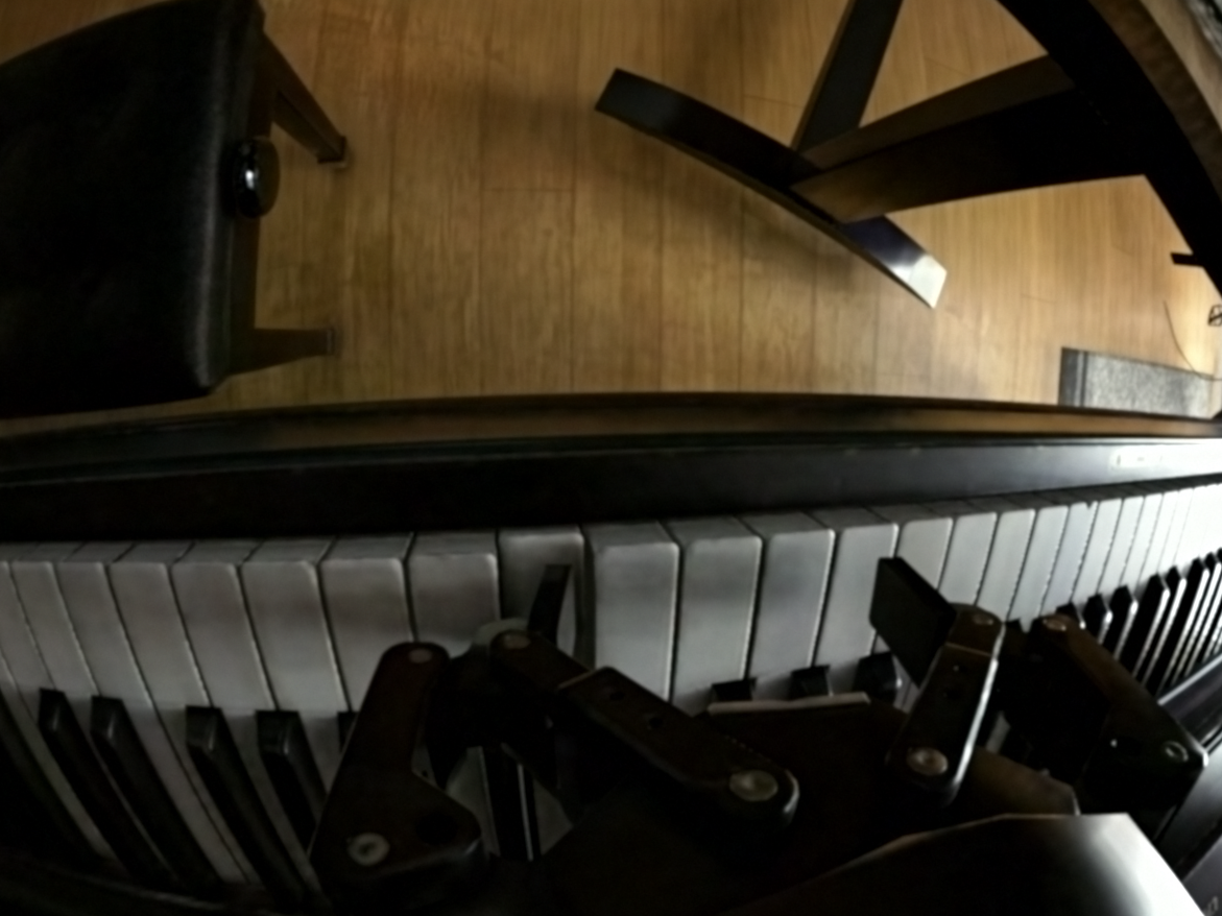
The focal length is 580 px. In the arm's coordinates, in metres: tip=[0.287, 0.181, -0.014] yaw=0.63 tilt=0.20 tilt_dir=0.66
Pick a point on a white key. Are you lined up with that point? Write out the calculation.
White key: pixel (1088, 572)
Where the gripper would land: (706, 562)
Gap right in the image ≈ 0.180 m
Gap up in the image ≈ -0.019 m
Image right, in the arm's axes = (cos(yaw), sin(yaw)) = (cos(0.63), sin(0.63)) = (0.808, 0.589)
Image up, in the arm's axes = (-sin(yaw), cos(yaw)) = (-0.589, 0.808)
Move = gap right × image right + gap up × image up = 0.180 × (0.808, 0.589) + (-0.019) × (-0.589, 0.808) = (0.157, 0.091) m
New position = tip + move = (0.287, 0.181) + (0.157, 0.091) = (0.444, 0.272) m
Length of the move = √(0.157² + 0.091²) = 0.181 m
Lined up (within 0.02 m)? 0.181 ≥ 0.02, so no
